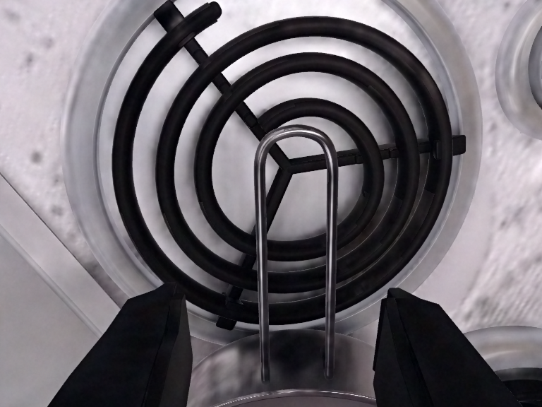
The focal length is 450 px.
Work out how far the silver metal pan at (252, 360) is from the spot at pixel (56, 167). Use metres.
Close to 0.084 meters.

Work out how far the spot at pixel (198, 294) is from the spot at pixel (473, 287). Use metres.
Close to 0.108 meters.

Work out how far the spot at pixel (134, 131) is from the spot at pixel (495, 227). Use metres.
Close to 0.133 meters.

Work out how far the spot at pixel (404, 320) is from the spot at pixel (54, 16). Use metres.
Close to 0.121 meters.

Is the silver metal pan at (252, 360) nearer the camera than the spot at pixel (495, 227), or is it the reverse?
That's the silver metal pan at (252, 360).

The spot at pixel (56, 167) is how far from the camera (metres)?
Somewhere near 0.139 meters.

